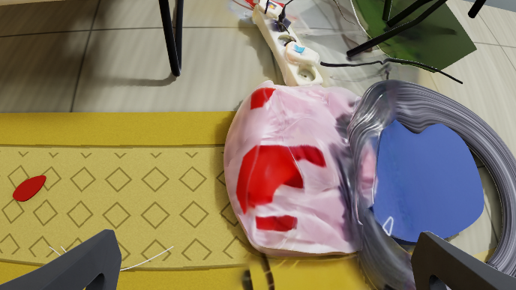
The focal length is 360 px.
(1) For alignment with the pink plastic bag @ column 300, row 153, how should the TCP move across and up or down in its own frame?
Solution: 5.7 centimeters right, 18.5 centimeters down
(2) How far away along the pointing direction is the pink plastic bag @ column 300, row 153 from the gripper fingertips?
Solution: around 37.5 centimeters
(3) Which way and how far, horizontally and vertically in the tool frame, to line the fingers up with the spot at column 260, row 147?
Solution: 0.3 centimeters left, 17.5 centimeters down
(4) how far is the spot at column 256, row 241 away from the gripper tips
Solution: around 41.2 centimeters
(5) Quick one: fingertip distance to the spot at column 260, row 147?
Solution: around 41.2 centimeters
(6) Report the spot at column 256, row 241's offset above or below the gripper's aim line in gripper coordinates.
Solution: 28.7 centimeters down
